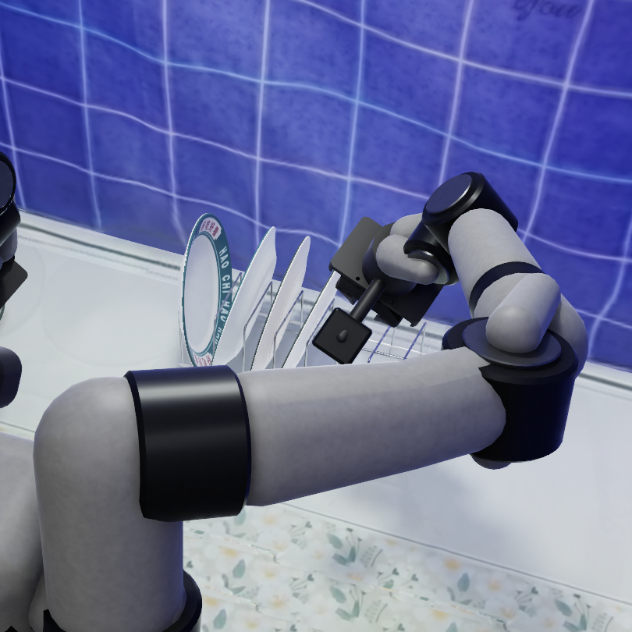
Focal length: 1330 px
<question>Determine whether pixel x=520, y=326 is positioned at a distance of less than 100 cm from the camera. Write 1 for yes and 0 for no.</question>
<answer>1</answer>
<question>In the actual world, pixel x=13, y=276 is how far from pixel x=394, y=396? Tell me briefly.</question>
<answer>Looks like 67.7 cm.</answer>
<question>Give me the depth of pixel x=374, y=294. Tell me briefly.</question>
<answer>122.2 cm, roughly.</answer>
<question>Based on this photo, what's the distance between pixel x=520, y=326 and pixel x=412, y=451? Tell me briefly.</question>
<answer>Roughly 10.9 cm in a straight line.</answer>
